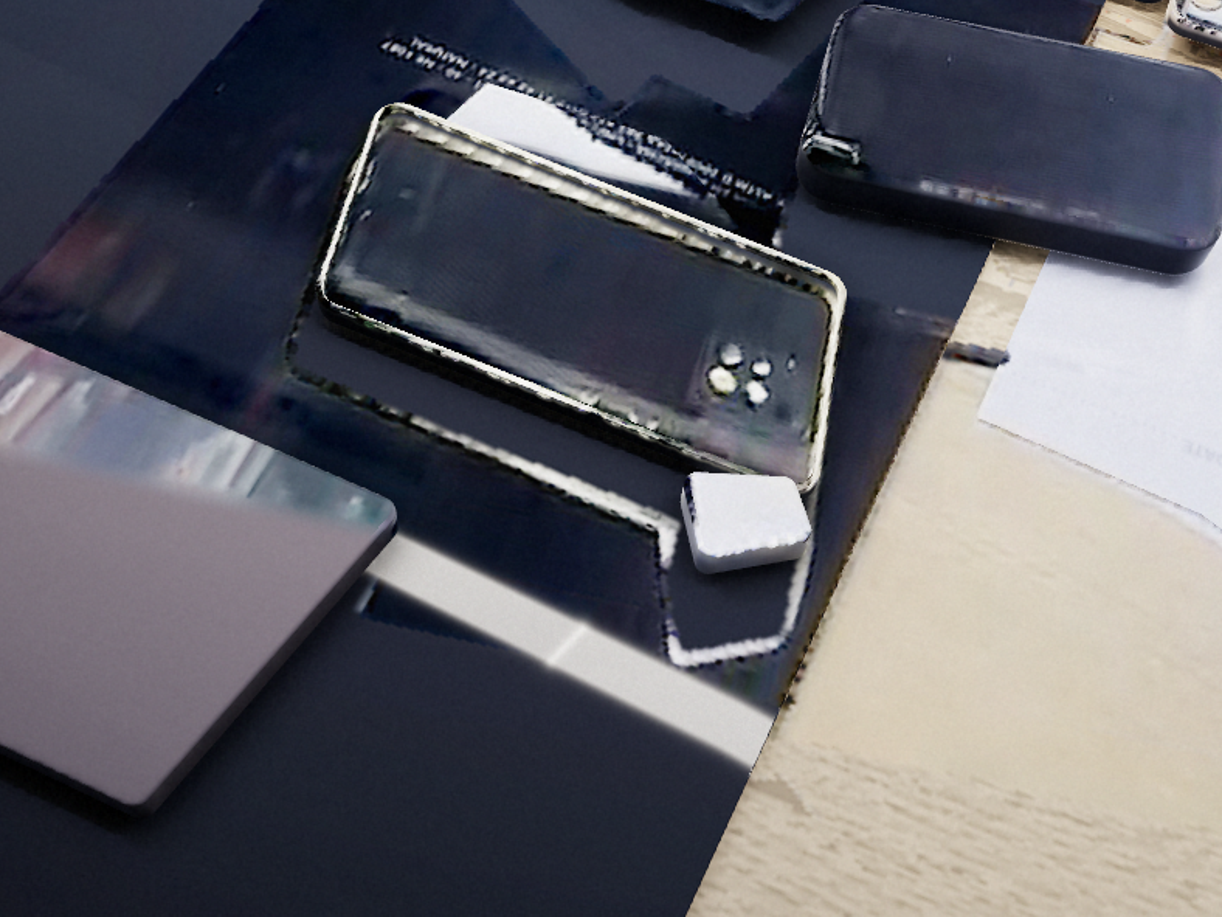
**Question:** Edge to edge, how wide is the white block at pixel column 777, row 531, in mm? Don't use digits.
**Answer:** Thirty-six millimetres.

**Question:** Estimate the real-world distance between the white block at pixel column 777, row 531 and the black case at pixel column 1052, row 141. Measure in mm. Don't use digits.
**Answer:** One hundred seventy-four millimetres.

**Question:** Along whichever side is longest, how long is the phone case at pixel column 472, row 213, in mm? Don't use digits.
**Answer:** One hundred seventy millimetres.

